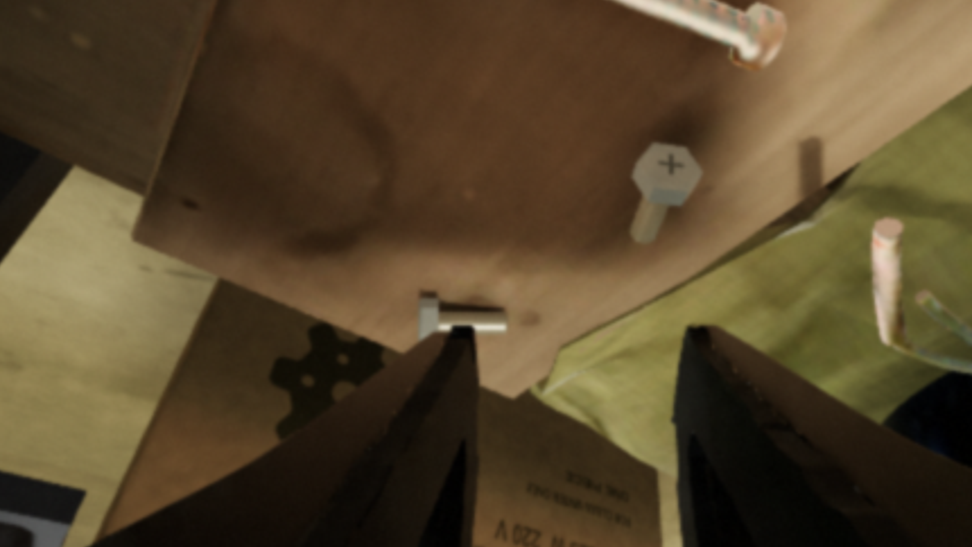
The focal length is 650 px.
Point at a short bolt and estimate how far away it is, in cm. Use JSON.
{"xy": [663, 168], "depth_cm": 10.4}
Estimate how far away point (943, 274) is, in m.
0.139
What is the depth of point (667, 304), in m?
0.152
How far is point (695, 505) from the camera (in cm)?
7.1
